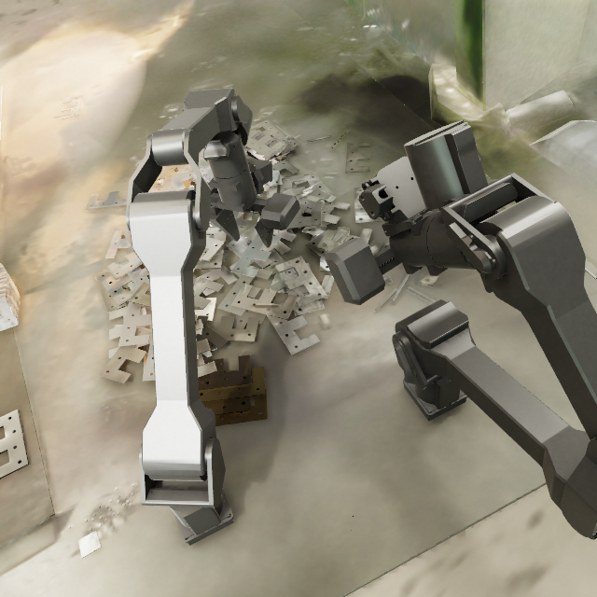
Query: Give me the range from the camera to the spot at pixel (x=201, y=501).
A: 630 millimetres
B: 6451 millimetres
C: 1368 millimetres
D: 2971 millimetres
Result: A: 630 millimetres
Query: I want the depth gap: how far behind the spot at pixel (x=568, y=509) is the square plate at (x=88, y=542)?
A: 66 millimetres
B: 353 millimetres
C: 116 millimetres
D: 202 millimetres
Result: D: 202 millimetres
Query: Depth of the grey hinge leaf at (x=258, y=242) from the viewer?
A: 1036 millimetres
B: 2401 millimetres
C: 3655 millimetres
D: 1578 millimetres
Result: A: 1036 millimetres
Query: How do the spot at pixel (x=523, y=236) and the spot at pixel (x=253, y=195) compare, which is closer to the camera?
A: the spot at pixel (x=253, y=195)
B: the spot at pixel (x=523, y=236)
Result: B: the spot at pixel (x=523, y=236)
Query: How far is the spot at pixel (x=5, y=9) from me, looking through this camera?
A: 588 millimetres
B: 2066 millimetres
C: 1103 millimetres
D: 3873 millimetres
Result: B: 2066 millimetres
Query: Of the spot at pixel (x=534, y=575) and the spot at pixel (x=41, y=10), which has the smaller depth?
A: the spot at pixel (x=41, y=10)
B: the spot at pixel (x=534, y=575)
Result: B: the spot at pixel (x=534, y=575)
